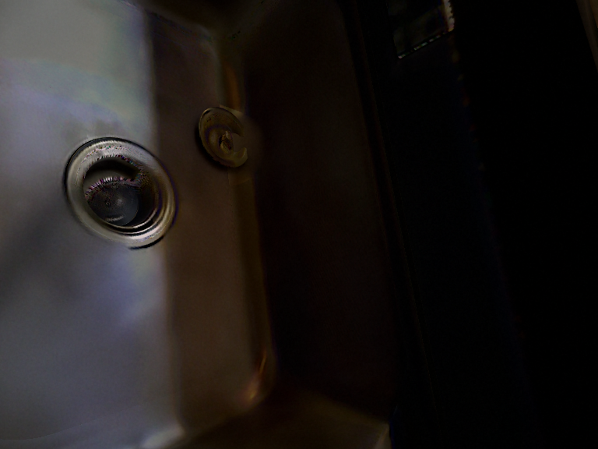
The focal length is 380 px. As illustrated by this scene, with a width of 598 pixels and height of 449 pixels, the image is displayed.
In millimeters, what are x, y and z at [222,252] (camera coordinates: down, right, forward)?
(33, -91, 456)

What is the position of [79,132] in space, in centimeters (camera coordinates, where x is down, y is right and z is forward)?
(-8.7, -20.8, 36.3)

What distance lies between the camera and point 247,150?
0.508 m

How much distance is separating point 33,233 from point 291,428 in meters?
0.275

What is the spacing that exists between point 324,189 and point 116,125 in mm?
229

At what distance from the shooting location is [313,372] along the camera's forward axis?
425 mm

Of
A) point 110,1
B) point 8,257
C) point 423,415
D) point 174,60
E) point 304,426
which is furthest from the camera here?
point 174,60

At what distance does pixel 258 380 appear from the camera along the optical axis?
17.41 inches

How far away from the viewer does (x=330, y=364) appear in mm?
417

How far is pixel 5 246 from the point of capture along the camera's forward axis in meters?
0.299

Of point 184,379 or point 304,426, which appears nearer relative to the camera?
point 304,426

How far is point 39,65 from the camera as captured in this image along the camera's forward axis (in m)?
0.348

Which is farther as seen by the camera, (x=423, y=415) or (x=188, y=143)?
(x=188, y=143)

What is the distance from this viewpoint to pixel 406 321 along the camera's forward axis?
389mm

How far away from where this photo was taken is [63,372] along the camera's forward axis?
308mm

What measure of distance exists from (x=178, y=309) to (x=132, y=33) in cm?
31.1

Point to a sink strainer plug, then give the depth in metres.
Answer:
(217, 138), 0.487 metres

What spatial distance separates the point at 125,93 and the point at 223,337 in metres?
0.285
